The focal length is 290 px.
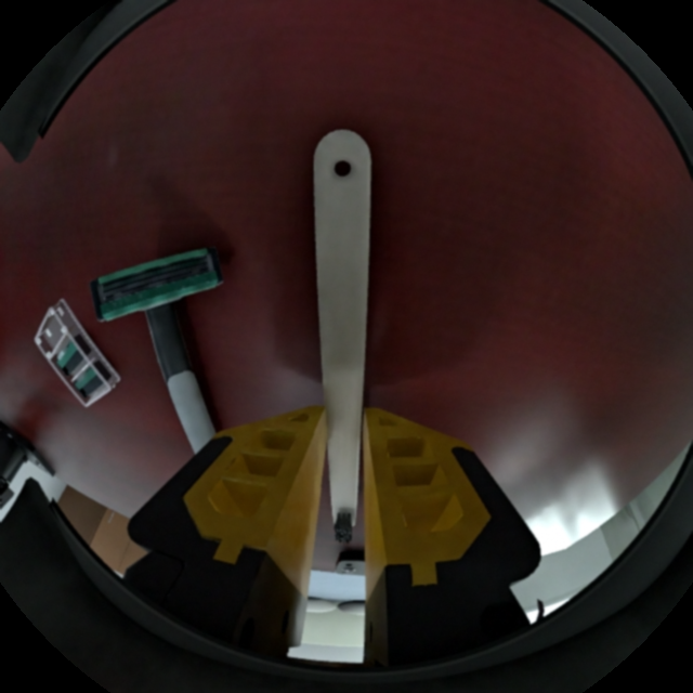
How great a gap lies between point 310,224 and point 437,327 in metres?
0.051

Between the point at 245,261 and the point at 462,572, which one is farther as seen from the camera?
the point at 245,261

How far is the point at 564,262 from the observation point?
0.073 metres

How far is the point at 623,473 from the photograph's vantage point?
0.518 ft

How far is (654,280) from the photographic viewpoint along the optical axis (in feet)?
0.229

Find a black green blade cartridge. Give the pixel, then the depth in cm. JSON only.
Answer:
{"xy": [180, 282], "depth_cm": 6.7}

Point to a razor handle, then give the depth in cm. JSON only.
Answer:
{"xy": [166, 328], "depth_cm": 8.2}

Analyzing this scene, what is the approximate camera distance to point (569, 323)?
85 mm

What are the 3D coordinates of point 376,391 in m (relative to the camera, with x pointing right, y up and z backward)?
(0.011, -0.017, -0.106)

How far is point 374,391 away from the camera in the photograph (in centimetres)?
10.6

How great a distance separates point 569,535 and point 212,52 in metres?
0.516

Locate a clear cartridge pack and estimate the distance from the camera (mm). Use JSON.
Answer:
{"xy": [54, 324], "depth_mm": 95}

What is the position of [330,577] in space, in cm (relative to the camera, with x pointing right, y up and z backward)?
(-9.0, -132.8, -128.7)

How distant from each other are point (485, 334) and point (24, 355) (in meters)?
0.279

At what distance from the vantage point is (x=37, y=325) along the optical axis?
0.098 meters

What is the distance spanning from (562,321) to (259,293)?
107mm

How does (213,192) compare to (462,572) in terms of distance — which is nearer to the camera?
(462,572)

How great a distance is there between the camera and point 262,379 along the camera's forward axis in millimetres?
106

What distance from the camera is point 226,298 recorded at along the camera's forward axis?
0.088m

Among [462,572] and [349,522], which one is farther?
[349,522]
